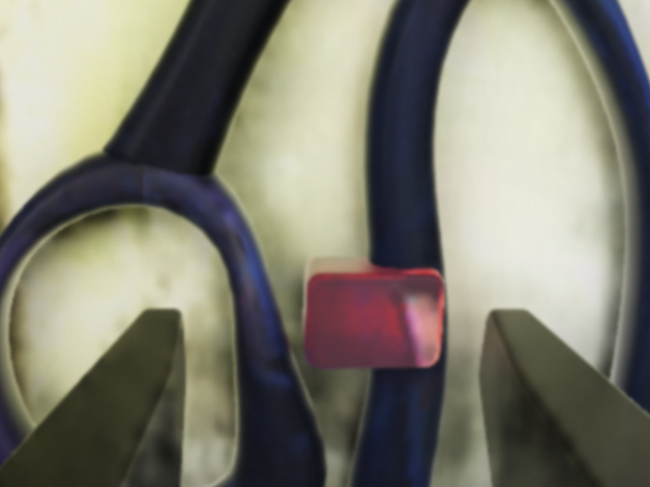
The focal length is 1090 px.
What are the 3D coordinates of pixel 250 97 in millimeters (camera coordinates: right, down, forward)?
(-9, -17, 126)

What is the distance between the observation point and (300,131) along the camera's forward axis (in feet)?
0.417

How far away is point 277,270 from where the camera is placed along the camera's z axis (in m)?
0.130

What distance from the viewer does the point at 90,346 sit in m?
0.131

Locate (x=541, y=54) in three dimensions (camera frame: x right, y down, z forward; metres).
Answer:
(0.025, -0.022, 0.127)

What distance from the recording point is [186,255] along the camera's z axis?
0.129 meters

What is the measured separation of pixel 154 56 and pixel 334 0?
2.2 centimetres

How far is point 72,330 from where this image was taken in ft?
0.427

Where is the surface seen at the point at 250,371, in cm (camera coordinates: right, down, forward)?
(-0.8, 1.4, 12.1)

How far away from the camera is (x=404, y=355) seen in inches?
4.67

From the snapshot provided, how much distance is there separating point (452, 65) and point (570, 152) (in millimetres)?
17

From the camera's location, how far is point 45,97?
125mm

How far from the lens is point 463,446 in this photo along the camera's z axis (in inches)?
5.31

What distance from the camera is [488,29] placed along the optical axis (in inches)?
4.96

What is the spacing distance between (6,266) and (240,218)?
26 millimetres

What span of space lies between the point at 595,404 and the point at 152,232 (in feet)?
0.184
